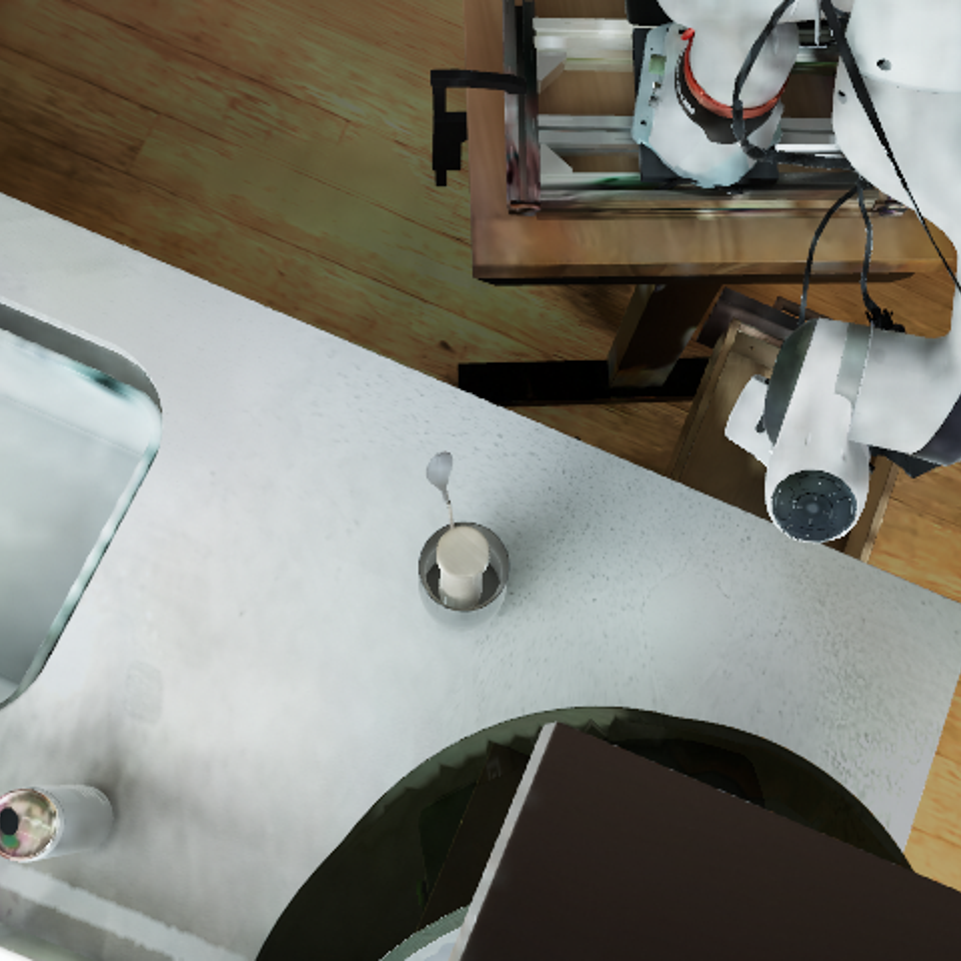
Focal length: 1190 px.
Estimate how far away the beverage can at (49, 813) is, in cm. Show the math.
Actual size ~ 5.4 cm
Edge pixels: (48, 786), (51, 856)
Size in the image = sqrt((51 - 48)**2 + (856 - 786)**2) = 70 px
Distance from the camera = focal length * actual size / size in the image = 1190 * 5.4 / 70 = 91.8 cm
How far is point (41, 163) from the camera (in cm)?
217.1
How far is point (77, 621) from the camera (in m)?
1.125
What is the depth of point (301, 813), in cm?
111.0
